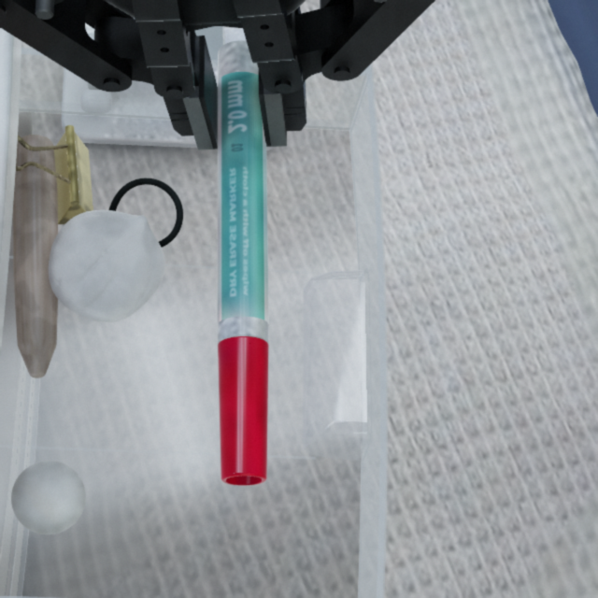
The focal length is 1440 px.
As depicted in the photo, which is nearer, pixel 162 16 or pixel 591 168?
pixel 162 16

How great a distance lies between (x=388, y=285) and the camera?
0.69 m

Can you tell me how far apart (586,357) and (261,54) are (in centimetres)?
33.5

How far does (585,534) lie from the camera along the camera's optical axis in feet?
2.15

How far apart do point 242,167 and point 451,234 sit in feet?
0.87

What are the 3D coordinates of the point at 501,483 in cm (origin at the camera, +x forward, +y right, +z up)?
(66.1, 9.3, -8.4)

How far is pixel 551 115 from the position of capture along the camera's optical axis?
2.436 ft

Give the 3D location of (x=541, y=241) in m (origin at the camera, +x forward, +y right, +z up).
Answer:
(0.711, 0.119, 0.028)

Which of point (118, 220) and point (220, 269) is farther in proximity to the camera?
point (118, 220)

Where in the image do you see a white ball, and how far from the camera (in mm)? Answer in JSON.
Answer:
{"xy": [45, 502], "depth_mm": 474}

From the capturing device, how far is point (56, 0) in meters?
0.40

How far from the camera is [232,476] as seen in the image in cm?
42.4

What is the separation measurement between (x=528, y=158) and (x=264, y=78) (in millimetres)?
327

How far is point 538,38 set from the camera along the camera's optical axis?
759 millimetres

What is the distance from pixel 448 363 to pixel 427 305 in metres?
0.03

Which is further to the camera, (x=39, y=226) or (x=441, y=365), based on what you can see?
(x=441, y=365)

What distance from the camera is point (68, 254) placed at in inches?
19.87

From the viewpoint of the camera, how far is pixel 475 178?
2.365ft
